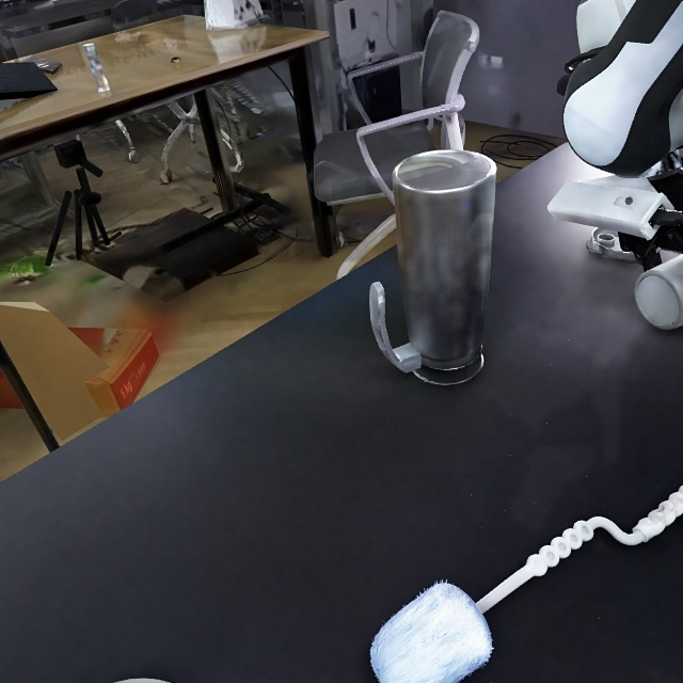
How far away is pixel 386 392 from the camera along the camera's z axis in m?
0.676

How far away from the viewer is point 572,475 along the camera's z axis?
0.561 m

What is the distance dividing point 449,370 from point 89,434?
15.75 inches

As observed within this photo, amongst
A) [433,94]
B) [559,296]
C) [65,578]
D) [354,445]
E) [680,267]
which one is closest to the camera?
[65,578]

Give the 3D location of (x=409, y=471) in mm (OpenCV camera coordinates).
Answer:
(64, 123, 586)

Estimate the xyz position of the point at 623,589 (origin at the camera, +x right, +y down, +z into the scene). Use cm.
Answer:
(21.6, 19.0, 47.2)

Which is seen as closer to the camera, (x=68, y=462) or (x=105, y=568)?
(x=105, y=568)

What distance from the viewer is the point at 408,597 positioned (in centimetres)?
48.7

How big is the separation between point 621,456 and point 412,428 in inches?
7.75

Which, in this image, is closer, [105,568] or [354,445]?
[105,568]

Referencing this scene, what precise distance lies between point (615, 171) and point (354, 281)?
1.369ft

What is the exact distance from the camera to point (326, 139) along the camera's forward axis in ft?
6.978

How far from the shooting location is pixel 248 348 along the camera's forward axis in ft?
2.520

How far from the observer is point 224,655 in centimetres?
46.7

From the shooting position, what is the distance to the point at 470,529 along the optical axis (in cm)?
52.8

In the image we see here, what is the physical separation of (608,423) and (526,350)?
0.432 feet

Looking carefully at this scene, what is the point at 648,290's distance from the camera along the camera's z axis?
0.699 metres

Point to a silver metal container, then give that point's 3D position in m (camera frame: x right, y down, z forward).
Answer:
(438, 183), at (0.085, -0.140, 0.543)
